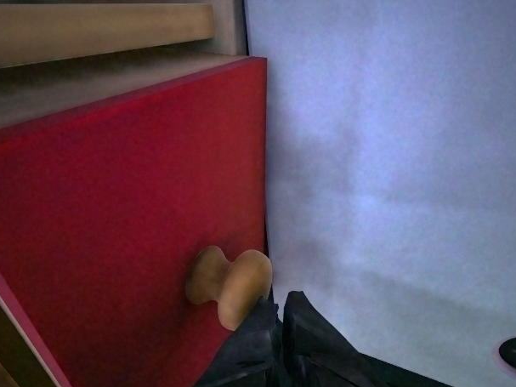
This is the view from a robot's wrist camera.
Can you see if the surface at [465, 114] is left of the fingertips?
Answer: no
tool tip to the surface at [84, 60], distance please
Round it.
Answer: 9 centimetres
Is my end effector aligned on the surface at [297, 131] inside 2 centimetres?
Answer: no
Tell me whether the surface at [465, 114] is above or below the gripper axis in the wrist view, and how far. Round it.
Answer: up by 5 centimetres
How far to go forward till I'm level with the surface at [465, 114]? Round it.
Answer: 2 centimetres
